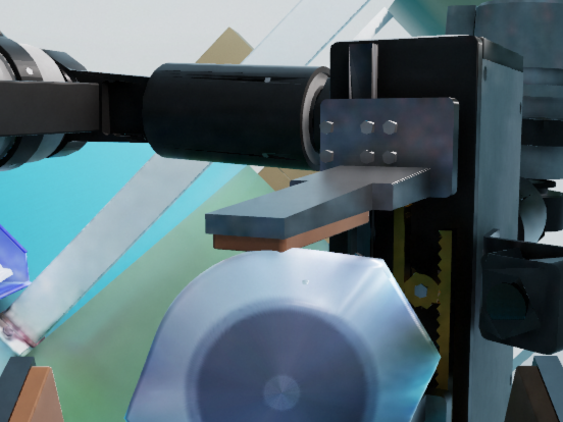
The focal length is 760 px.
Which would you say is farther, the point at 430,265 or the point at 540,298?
the point at 430,265

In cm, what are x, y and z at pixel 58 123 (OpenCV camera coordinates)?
(-14.1, -5.5, 48.4)

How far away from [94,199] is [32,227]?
0.755 feet

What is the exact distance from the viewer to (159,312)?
0.94 m

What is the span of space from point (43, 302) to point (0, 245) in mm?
72

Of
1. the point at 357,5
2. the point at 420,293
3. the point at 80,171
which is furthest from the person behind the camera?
the point at 80,171

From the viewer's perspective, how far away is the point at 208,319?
134mm

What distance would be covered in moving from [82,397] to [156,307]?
11.38 inches

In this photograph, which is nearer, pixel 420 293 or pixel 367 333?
pixel 367 333

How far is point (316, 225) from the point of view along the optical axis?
0.482 ft

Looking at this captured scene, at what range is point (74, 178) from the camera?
107.4 centimetres

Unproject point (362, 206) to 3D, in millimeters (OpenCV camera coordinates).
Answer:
(18, -1, 170)

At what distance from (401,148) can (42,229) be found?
72.1cm

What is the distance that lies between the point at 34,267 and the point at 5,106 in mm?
363

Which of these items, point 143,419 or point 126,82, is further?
point 126,82

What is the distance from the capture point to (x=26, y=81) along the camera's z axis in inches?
18.01

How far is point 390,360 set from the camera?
134mm

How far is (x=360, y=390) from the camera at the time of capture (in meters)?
0.13

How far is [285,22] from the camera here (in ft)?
1.97

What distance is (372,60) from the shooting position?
216 mm

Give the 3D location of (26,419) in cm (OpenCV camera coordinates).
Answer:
(-3.7, 3.1, 11.1)

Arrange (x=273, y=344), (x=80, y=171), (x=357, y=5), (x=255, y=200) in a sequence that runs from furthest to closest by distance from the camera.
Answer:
(x=80, y=171), (x=357, y=5), (x=255, y=200), (x=273, y=344)

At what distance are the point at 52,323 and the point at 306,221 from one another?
0.55 meters
